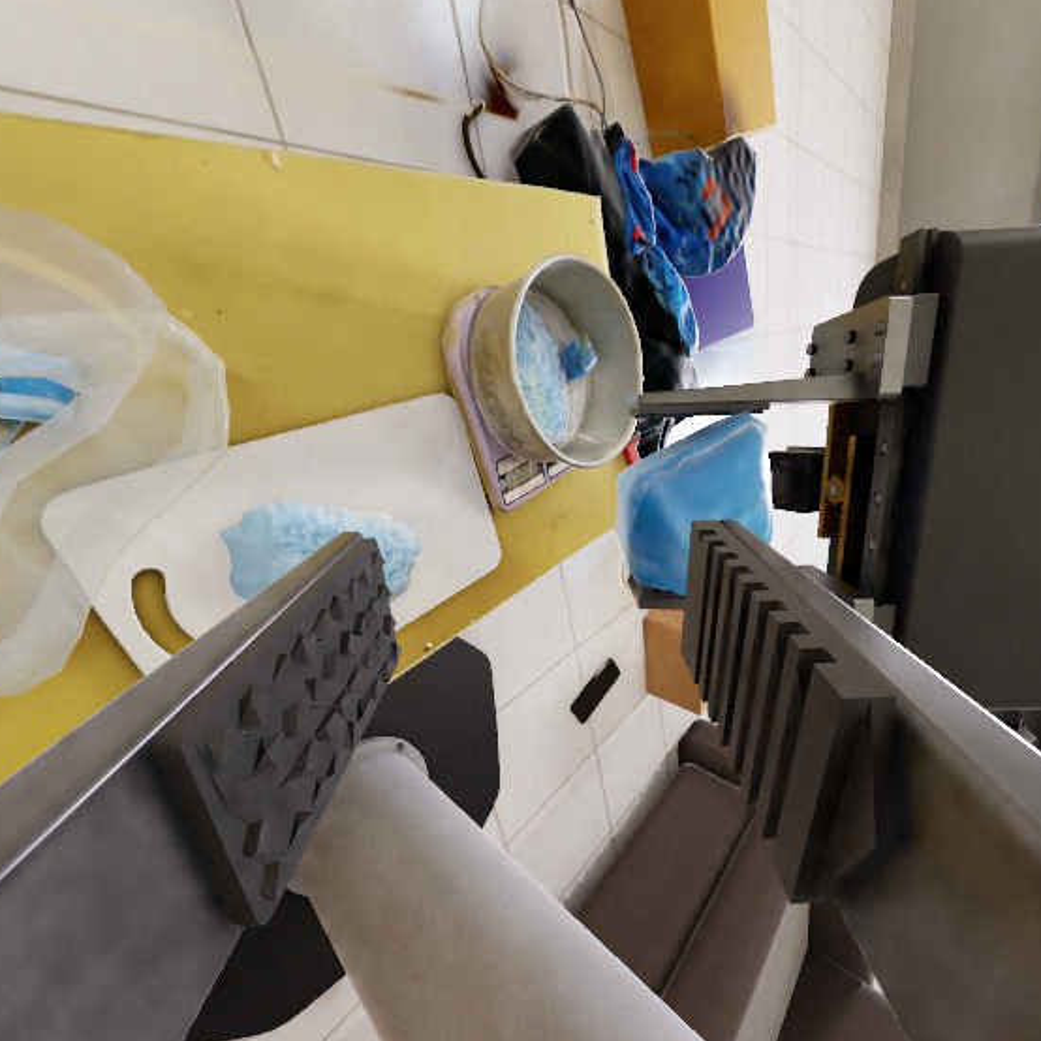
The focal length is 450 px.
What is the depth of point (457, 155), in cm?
67.9
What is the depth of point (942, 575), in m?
0.131
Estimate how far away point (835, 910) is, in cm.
123.9
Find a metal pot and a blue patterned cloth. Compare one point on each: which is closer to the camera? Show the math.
Metal pot: at (557, 277), depth ≈ 44.6 cm
Blue patterned cloth: at (686, 230), depth ≈ 88.4 cm
Depths: 44.6 < 88.4
Answer: metal pot
